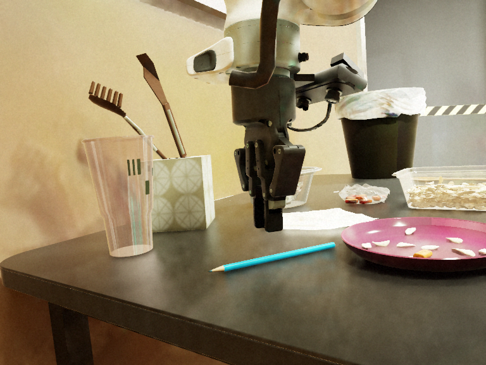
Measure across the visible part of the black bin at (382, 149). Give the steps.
Real size ≈ 28.1 cm
Edge pixels: (378, 90), (389, 178)
Size in the image = √((389 - 378)² + (178 - 90)²) = 89 px
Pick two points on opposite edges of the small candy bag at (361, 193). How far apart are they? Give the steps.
Real size ≈ 10.5 cm
Edge pixels: (338, 193), (387, 193)
Size in the image = 387 - 338 = 49 px
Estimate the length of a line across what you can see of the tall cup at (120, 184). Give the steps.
Real size ≈ 16.9 cm
Edge pixels: (117, 136), (126, 256)
Size in the image = √((126 - 117)² + (256 - 136)²) = 120 px
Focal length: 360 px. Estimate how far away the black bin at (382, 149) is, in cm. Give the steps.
Distance = focal length × real size / size in the image = 360 × 28.1 / 89 = 113.7 cm
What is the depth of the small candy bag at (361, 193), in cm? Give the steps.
Distance = focal length × real size / size in the image = 360 × 10.5 / 49 = 77.1 cm
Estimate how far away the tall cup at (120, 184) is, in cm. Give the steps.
Distance = focal length × real size / size in the image = 360 × 16.9 / 120 = 50.7 cm
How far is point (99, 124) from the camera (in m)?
0.727
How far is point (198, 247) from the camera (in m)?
0.539
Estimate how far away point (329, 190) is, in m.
1.022
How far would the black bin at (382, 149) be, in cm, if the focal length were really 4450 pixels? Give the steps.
Distance = focal length × real size / size in the image = 4450 × 28.1 / 89 = 1405.0 cm
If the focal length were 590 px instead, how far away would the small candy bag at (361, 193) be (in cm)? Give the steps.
Distance = focal length × real size / size in the image = 590 × 10.5 / 49 = 126.4 cm
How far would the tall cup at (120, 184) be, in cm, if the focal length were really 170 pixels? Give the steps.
Distance = focal length × real size / size in the image = 170 × 16.9 / 120 = 23.9 cm
